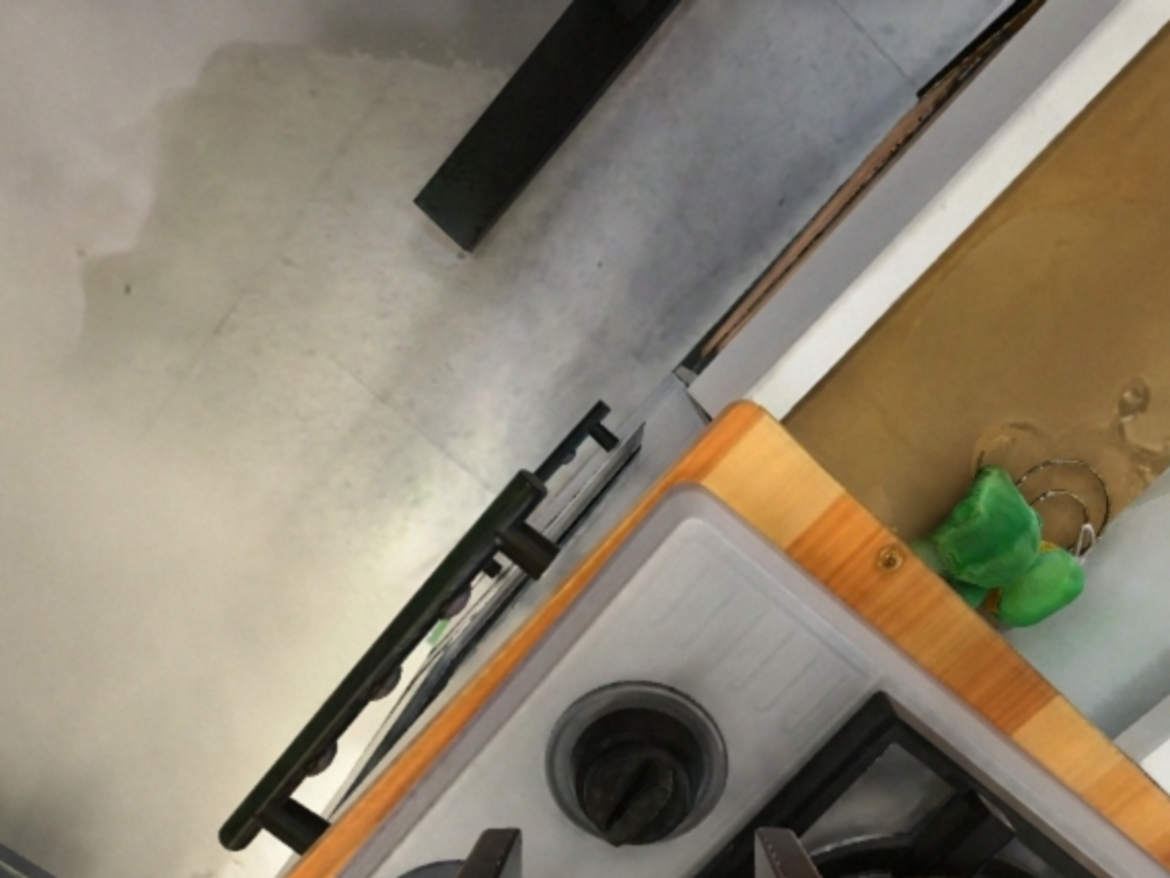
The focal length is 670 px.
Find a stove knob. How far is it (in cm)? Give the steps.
Pixel: (638, 749)
Opposite edges: (589, 820), (684, 724)
Apparent size = √((684 - 589)² + (820 - 724)²) = 135 px
True size ≈ 3.4 cm
Depth = focal length × true size / apparent size = 670 × 3.4 / 135 = 16.9 cm
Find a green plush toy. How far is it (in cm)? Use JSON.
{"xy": [979, 531], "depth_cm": 25.2}
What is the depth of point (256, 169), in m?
0.70
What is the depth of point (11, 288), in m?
0.72
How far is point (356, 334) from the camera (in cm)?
73.5
